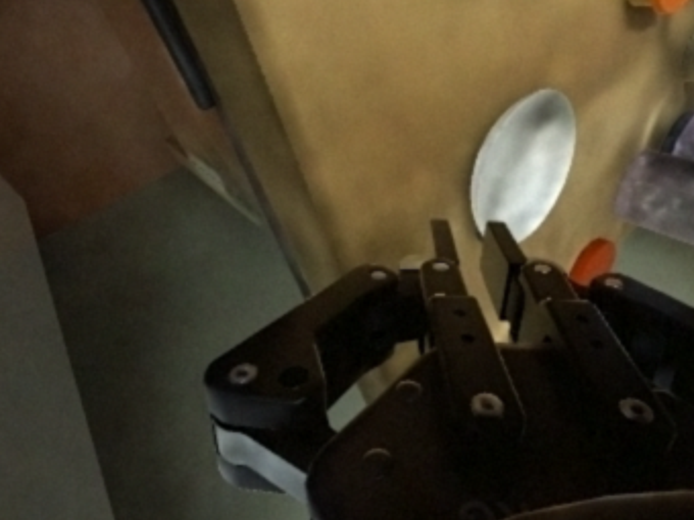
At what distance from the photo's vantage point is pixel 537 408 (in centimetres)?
7.8

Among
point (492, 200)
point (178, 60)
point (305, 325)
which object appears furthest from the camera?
point (492, 200)

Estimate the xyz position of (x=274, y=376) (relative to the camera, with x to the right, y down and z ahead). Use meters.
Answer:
(-0.013, 0.022, 0.084)

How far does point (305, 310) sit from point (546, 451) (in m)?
0.058

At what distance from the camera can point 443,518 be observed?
6.1cm

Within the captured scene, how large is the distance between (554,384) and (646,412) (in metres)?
0.018

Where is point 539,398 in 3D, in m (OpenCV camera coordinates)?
(0.037, 0.027, 0.080)

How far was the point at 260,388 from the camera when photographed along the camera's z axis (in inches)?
3.19

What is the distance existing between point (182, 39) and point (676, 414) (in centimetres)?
23.3

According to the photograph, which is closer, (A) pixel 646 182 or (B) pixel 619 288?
(B) pixel 619 288

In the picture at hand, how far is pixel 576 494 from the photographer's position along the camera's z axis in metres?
0.063

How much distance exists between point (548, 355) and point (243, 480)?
2.69 inches

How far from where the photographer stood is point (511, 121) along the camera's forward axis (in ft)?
0.825

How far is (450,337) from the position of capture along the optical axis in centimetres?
8.6

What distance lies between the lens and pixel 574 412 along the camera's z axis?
0.077 meters

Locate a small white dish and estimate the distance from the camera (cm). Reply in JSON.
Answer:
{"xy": [503, 182], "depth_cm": 27.9}

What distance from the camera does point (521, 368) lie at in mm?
88

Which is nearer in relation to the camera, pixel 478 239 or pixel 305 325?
pixel 305 325
